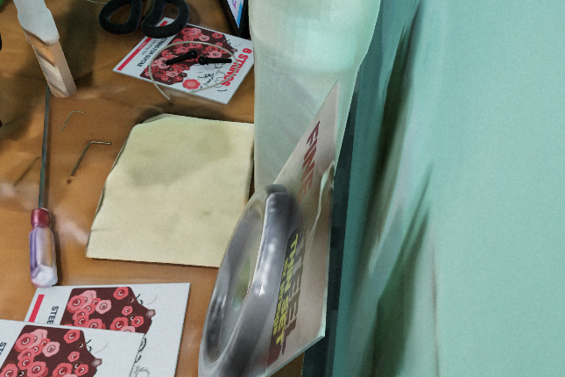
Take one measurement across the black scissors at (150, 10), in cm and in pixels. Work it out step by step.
Real size ≈ 8.1 cm
Edges: (100, 10), (189, 10)
Size in pixels = 189 - 100 = 89 px
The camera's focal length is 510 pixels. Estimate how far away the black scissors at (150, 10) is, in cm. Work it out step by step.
Distance from the camera = focal length × real size / size in pixels = 510 × 8.1 / 89 = 46.4 cm
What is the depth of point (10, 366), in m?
0.287
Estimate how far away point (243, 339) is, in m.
0.209
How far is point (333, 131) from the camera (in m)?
0.204
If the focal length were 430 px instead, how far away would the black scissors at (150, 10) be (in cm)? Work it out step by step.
Distance from the camera = focal length × real size / size in pixels = 430 × 8.1 / 89 = 39.1 cm
